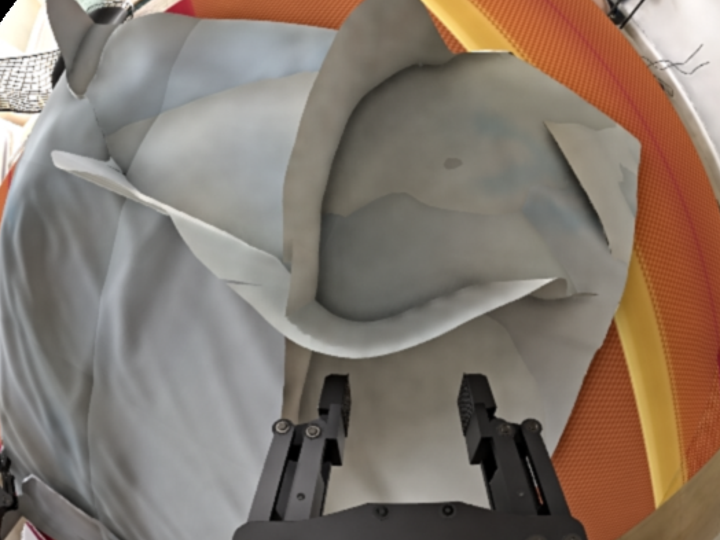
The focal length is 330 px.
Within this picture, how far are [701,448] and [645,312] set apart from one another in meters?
0.226

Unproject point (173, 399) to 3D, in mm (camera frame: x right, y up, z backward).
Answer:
(-167, -110, -241)

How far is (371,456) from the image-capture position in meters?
0.207

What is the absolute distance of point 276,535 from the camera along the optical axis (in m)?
0.059

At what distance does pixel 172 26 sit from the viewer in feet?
0.753

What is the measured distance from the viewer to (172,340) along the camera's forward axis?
0.800ft

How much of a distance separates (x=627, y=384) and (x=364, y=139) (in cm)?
29.6

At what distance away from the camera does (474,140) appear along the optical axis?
203 mm

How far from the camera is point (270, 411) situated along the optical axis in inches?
9.15

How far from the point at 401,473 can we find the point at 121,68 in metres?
0.470

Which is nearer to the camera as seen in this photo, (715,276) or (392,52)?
(392,52)

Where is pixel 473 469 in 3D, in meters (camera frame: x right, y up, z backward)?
(0.083, -0.150, -0.203)

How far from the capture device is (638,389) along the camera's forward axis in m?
0.205

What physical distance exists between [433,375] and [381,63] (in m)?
0.198

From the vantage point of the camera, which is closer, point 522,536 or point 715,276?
point 522,536

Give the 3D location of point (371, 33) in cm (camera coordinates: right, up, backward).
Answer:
(0.3, 10.7, -12.1)

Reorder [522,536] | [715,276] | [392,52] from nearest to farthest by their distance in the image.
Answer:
[522,536], [392,52], [715,276]

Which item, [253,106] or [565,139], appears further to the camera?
[253,106]

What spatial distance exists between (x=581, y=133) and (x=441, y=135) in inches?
4.64

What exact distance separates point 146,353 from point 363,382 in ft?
0.659

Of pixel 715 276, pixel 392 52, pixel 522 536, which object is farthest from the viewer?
pixel 715 276

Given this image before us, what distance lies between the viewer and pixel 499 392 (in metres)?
0.207

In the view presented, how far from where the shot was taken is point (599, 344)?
0.638 ft
